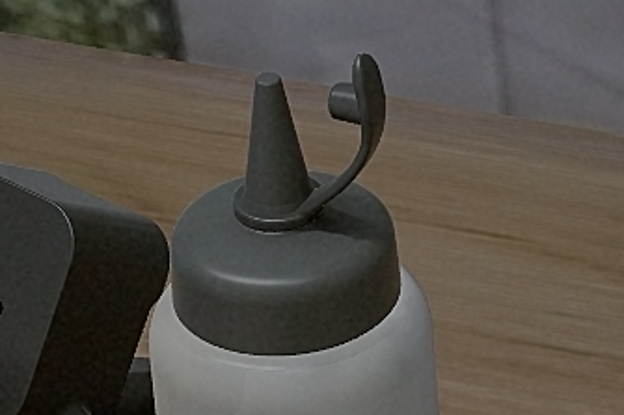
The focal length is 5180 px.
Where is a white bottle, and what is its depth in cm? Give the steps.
Location: (254, 317)
Edge pixels: (155, 309), (398, 259)
Size in pixels = sqrt((398 - 155)^2 + (309 - 259)^2) = 248 px
Physical size ≈ 5.5 cm
Distance = focal length * physical size / size in pixels = 5180 * 5.5 / 248 = 114.9 cm
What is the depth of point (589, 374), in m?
1.439
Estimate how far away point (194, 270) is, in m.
1.079
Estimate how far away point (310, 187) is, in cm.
108.2
